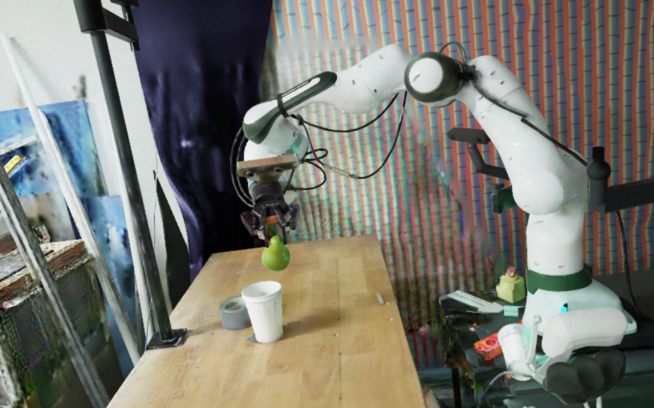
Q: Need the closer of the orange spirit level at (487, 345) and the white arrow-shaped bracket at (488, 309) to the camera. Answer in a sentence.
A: For the orange spirit level at (487, 345) versus the white arrow-shaped bracket at (488, 309), closer to the camera is the orange spirit level.
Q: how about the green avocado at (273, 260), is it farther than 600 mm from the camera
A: Yes.
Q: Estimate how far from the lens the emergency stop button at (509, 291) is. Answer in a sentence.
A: From the viewpoint of this photo, the emergency stop button at (509, 291) is 1284 mm away.
